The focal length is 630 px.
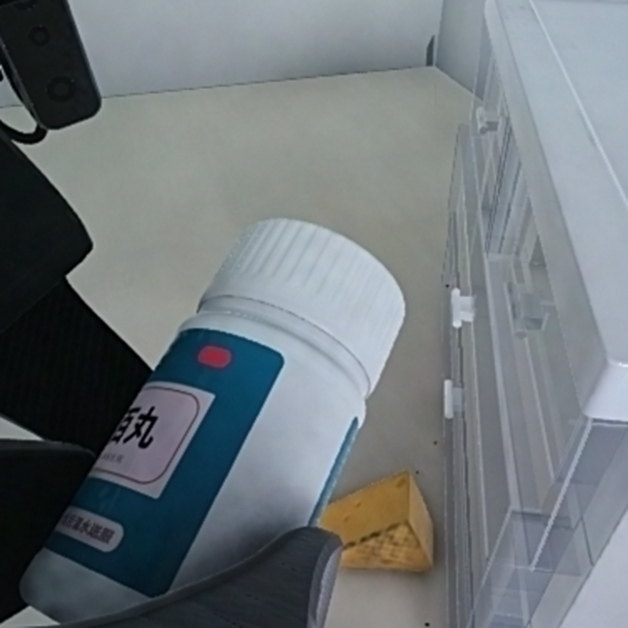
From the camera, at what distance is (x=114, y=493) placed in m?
0.087

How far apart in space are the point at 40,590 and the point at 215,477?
26 mm

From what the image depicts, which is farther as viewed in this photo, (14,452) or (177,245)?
(177,245)

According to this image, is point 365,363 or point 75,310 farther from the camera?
point 75,310

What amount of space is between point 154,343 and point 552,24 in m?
0.340

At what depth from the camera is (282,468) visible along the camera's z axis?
0.091 meters

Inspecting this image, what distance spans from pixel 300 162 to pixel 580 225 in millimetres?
571

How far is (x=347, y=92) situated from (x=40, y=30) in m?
0.741

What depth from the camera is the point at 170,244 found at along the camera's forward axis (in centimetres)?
58.8

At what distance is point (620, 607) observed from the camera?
0.189 meters

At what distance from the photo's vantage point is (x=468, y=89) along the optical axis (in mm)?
892

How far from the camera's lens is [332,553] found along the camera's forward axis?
0.081m

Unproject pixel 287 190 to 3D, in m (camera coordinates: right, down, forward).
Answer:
(-0.027, -0.129, 0.665)

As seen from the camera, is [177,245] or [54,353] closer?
[54,353]

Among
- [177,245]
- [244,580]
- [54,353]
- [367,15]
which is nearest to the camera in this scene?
[244,580]

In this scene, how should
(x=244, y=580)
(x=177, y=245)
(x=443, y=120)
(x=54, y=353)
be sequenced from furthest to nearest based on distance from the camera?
(x=443, y=120) → (x=177, y=245) → (x=54, y=353) → (x=244, y=580)

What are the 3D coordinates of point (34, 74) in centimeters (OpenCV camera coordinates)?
(-8.3, -7.2, 19.5)

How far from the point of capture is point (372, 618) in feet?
1.047

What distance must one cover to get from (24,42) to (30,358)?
0.319 ft

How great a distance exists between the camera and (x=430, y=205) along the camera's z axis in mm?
642

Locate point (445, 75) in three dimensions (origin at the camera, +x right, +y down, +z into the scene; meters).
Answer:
(0.198, -0.355, 0.935)

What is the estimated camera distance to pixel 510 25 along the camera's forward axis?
318mm

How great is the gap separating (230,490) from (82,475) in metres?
0.030
